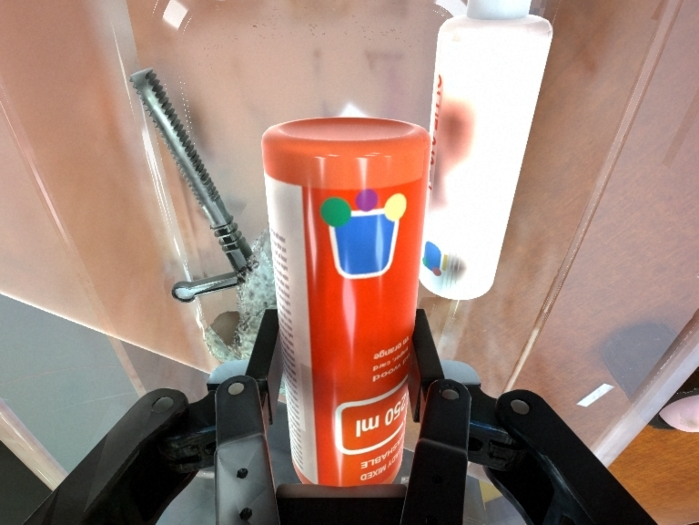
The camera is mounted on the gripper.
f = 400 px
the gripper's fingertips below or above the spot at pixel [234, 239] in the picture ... below
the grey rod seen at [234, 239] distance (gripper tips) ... 125 millimeters
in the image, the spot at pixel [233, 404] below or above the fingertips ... below
